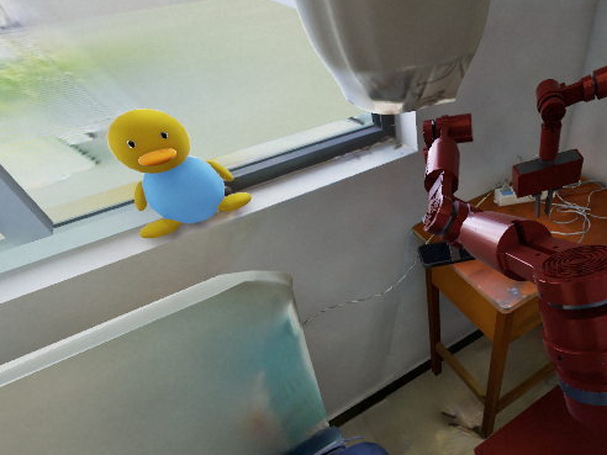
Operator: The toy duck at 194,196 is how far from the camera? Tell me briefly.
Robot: The toy duck at 194,196 appears at a camera distance of 847 mm.
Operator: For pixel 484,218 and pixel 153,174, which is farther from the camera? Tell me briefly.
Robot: When pixel 484,218 and pixel 153,174 are compared by camera distance, the farther is pixel 153,174.
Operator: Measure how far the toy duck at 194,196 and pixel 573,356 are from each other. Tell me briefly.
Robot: The distance of the toy duck at 194,196 from pixel 573,356 is about 738 mm.
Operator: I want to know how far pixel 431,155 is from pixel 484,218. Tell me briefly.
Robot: Pixel 484,218 lies at a distance from pixel 431,155 of about 263 mm.
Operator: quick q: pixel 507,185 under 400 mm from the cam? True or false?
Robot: false
